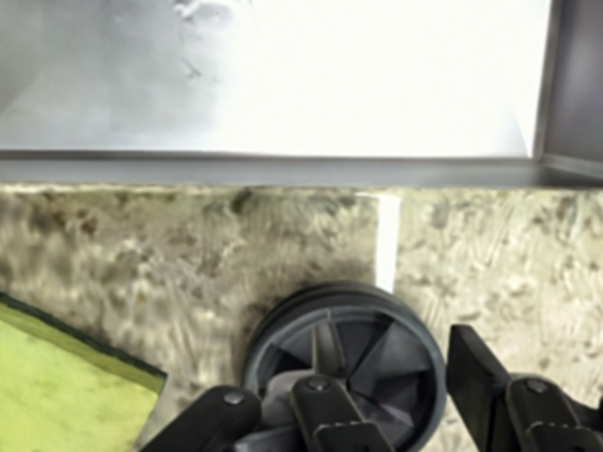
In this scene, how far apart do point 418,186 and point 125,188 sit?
0.395 feet

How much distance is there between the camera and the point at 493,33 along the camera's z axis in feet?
1.196

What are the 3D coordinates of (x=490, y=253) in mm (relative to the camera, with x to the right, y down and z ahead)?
(81, 12, 229)

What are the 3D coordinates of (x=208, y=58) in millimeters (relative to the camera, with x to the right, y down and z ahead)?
(-60, -108, 359)

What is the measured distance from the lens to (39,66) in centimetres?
35.5

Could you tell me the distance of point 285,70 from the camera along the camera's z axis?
36.3 centimetres

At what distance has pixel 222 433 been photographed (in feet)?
0.334

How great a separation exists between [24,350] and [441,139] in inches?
11.20

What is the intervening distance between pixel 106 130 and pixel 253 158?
9.8 centimetres

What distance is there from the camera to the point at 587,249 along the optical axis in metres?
0.230

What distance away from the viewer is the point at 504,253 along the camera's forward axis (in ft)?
0.752

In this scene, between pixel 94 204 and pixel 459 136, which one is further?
pixel 459 136

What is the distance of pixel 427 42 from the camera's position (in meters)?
0.364

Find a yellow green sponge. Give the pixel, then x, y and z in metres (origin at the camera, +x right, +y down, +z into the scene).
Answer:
[6, 394], at (-0.116, 0.067, 0.213)

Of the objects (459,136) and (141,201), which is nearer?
(141,201)

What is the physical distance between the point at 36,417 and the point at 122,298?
5.7 centimetres

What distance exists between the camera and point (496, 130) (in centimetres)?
37.6
